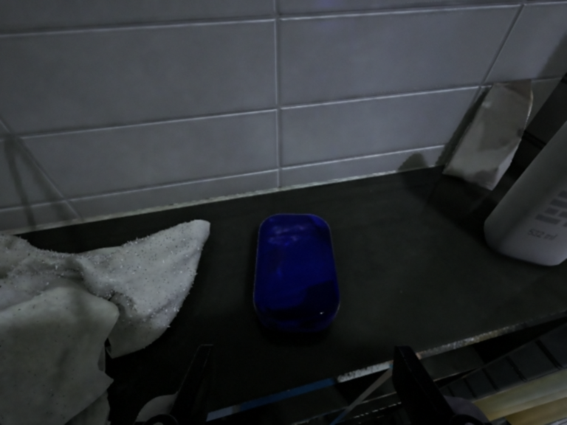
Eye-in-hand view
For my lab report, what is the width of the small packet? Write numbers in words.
fifty-eight millimetres
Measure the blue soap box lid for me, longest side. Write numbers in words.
one hundred six millimetres
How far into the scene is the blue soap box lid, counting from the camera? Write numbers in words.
two hundred thirty-one millimetres
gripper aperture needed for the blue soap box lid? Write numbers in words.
sixty-eight millimetres
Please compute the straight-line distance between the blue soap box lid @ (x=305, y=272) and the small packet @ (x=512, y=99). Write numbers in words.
two hundred ninety-three millimetres
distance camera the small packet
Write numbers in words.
two hundred ninety-seven millimetres
